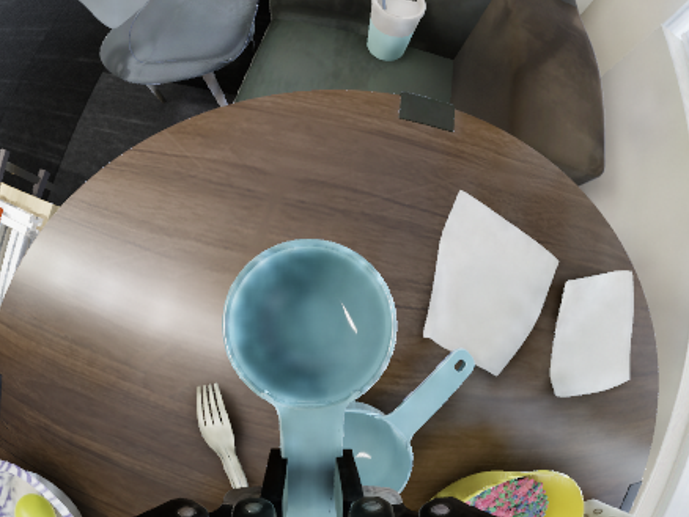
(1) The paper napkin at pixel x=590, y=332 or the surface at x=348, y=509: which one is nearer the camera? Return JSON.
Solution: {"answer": "surface at x=348, y=509"}
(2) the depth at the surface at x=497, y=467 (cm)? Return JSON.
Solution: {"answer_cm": 28.3}
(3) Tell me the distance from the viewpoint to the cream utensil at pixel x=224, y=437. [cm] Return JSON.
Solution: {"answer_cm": 24.8}
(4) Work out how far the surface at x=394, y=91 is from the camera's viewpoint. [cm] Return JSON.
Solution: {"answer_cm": 107.6}
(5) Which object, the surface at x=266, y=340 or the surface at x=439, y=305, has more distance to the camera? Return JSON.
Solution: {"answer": "surface at x=439, y=305"}
